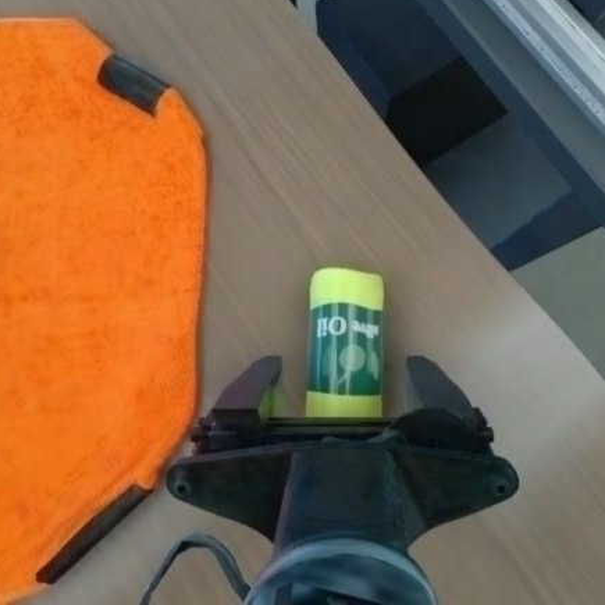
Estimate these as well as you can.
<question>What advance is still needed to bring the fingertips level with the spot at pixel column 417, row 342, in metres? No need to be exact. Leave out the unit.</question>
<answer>0.03</answer>
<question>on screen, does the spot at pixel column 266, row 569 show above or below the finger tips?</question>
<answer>below</answer>
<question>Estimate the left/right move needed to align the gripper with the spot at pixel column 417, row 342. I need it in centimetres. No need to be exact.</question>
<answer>right by 4</answer>
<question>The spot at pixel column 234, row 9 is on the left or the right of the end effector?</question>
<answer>left</answer>
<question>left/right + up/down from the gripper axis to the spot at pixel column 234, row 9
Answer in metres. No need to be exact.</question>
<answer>left by 0.07, up by 0.19</answer>
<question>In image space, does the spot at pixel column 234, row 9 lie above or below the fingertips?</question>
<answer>above</answer>
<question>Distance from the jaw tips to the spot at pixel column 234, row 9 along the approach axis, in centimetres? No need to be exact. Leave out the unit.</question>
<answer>10</answer>
